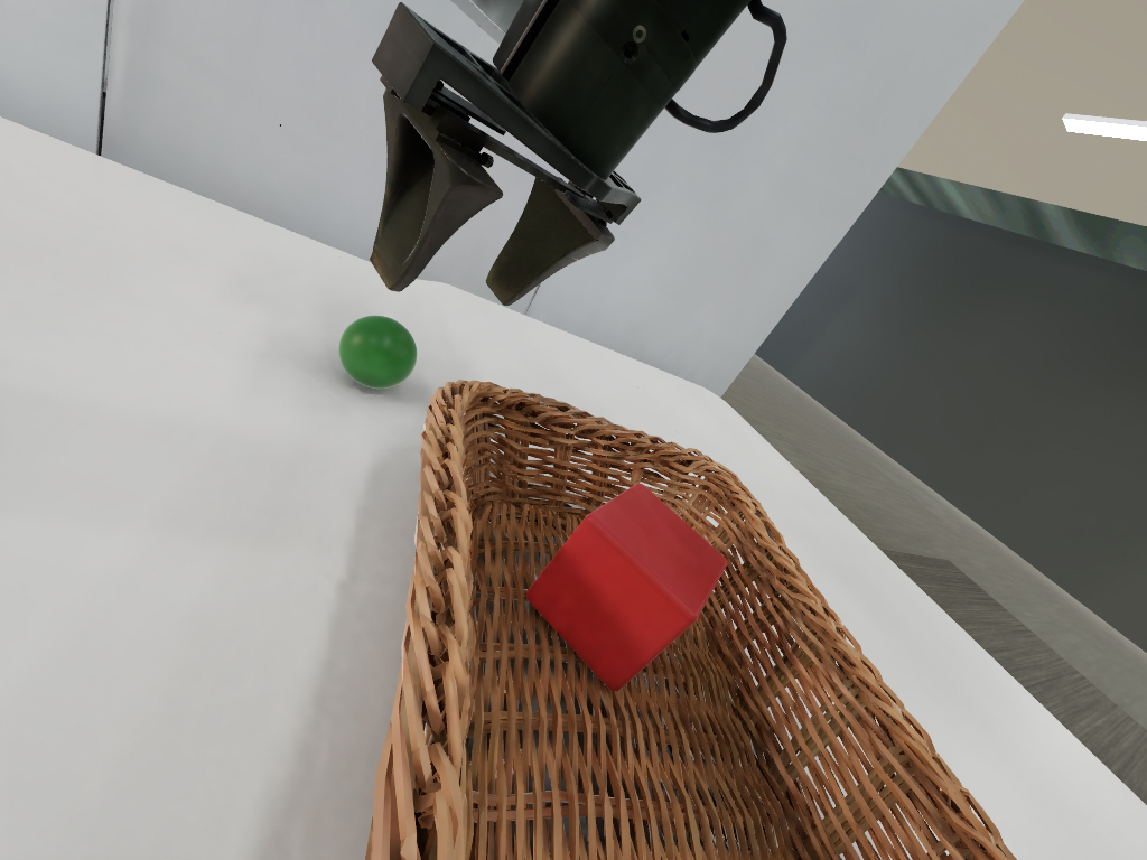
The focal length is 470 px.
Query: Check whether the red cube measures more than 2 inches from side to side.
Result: Yes.
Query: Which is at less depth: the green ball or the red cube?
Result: The red cube.
